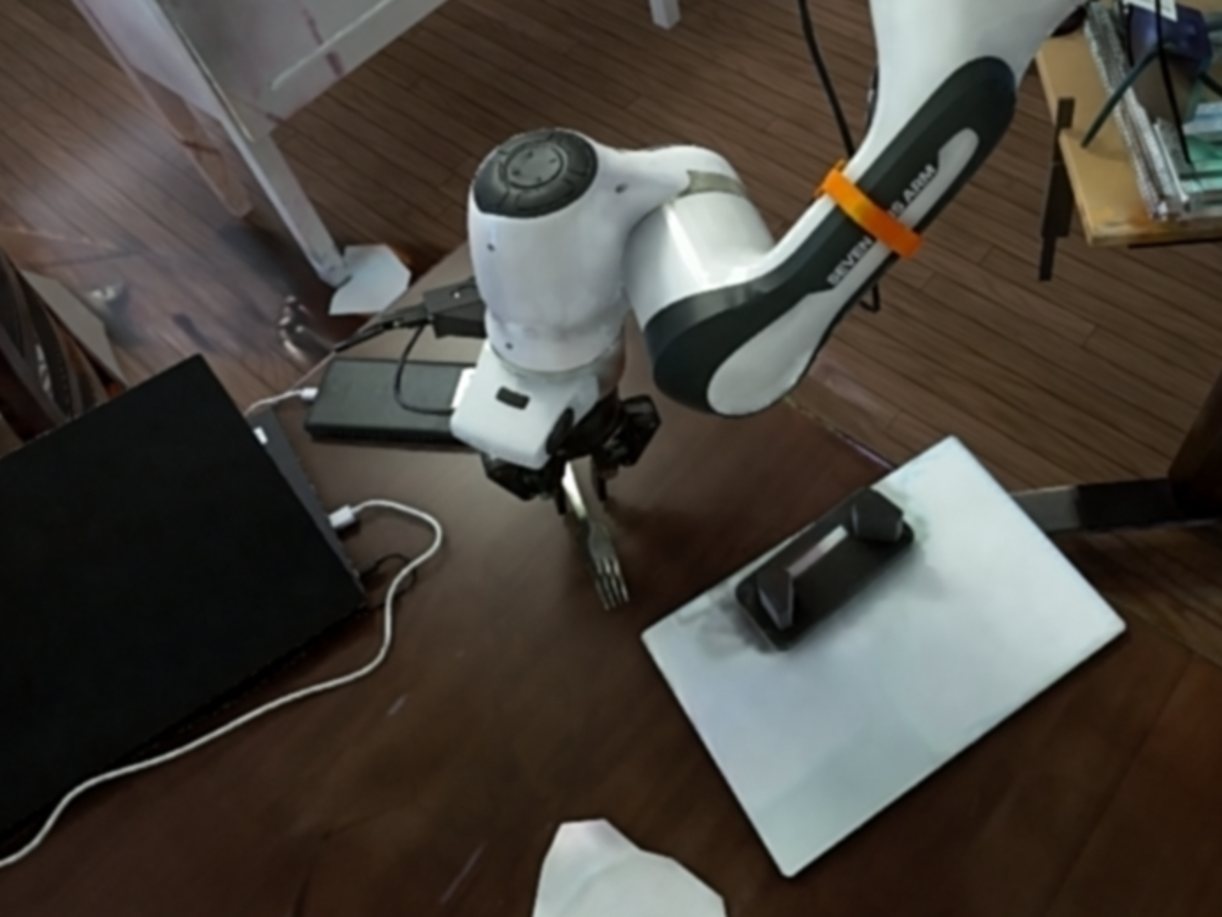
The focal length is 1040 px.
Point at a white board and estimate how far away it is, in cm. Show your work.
Position in the image: (889, 635)
Opposite edges: (713, 758), (1033, 521)
Size in pixels = √((1033 - 713)² + (758 - 521)²) = 398 px
Physical size ≈ 29.9 cm
Depth = focal length × physical size / size in pixels = 1040 × 29.9 / 398 = 78.1 cm
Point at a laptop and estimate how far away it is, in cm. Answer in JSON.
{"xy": [164, 580], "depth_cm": 75.6}
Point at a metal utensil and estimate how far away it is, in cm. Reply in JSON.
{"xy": [590, 541], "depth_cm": 83.2}
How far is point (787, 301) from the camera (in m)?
0.560
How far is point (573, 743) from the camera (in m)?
0.749
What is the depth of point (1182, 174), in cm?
93.8
